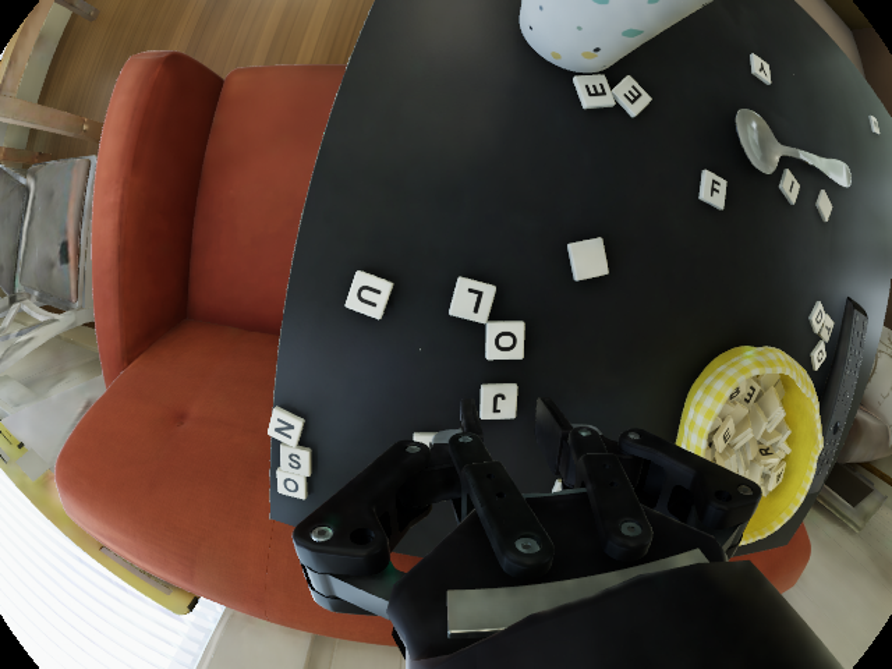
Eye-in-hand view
### Give the horizontal offset in the image from the fingertips to the silver spoon at <758, 152>. Reply in plain English.
With respect to the gripper tips, the lateral displacement of the silver spoon at <758, 152> is 17.6 cm to the right.

### Give the horizontal offset in the image from the fingertips to the blank white tile at <584, 255>. Reply in plain English.
With respect to the gripper tips, the lateral displacement of the blank white tile at <584, 255> is 4.0 cm to the right.

### Give the horizontal offset in the image from the fingertips to the spot at pixel <514, 3>. Reply in plain English.
With respect to the gripper tips, the lateral displacement of the spot at pixel <514, 3> is 1.0 cm to the right.

### Give the horizontal offset in the image from the fingertips to the spot at pixel <534, 154>. Reply in plain English.
With respect to the gripper tips, the lateral displacement of the spot at pixel <534, 154> is 1.6 cm to the right.

